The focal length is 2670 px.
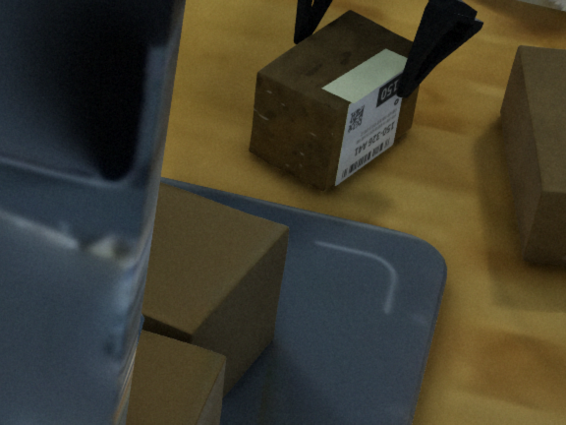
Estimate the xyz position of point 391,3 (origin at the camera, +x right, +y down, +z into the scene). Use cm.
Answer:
(8.8, -16.9, 215.3)

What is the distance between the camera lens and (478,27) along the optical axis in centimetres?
193.5

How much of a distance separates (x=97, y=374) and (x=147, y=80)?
18.9 centimetres

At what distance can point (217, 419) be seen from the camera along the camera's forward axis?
1.611 metres

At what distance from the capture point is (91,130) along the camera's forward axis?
1315 millimetres

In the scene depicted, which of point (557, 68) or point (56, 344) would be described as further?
point (557, 68)

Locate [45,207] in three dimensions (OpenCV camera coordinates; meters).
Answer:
(-0.120, -0.003, 1.348)

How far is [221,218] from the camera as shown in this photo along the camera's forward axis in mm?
1706

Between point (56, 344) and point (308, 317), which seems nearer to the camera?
point (56, 344)

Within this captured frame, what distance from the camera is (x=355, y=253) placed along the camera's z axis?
1.845 metres

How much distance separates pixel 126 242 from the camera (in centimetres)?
135.0

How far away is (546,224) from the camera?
6.154 feet

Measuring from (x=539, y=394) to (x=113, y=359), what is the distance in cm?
46.7

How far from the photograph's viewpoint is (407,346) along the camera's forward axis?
1770 mm

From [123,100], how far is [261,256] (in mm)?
387

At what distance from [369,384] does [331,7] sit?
0.487 meters

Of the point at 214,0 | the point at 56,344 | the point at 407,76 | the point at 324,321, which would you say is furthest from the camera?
the point at 214,0

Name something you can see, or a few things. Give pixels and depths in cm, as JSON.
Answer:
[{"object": "brown parcel", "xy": [336, 82], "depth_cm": 190.9}]
